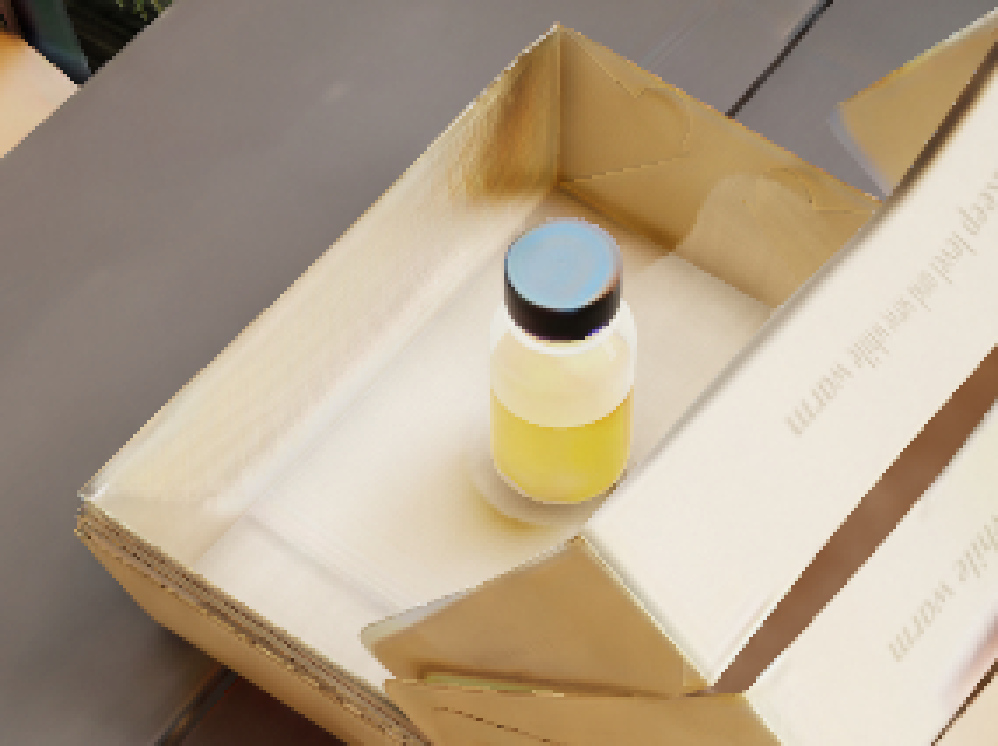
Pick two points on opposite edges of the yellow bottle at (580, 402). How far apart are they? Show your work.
Actual size ≈ 3.7 cm
Edges: (490, 402), (633, 402)
Size in pixels = 633 - 490 = 143 px
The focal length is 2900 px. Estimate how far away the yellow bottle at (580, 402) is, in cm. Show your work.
Depth = focal length * actual size / size in pixels = 2900 * 3.7 / 143 = 75.0 cm
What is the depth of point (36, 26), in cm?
123.1
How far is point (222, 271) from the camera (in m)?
0.850
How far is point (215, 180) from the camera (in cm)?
87.4
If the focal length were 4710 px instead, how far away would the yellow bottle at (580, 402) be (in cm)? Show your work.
Depth = focal length * actual size / size in pixels = 4710 * 3.7 / 143 = 121.9 cm
